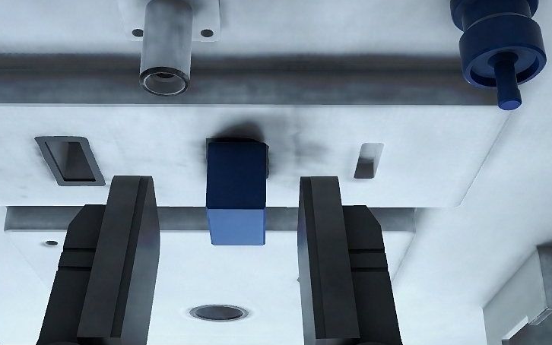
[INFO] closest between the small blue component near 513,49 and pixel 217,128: the small blue component near 513,49
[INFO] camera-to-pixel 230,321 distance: 28.7 cm
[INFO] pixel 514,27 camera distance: 12.4 cm
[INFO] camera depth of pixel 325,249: 12.9 cm
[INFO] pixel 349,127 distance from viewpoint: 15.9 cm
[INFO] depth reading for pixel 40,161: 17.1 cm
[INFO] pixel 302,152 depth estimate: 16.8 cm
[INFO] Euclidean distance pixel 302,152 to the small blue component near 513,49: 5.7 cm
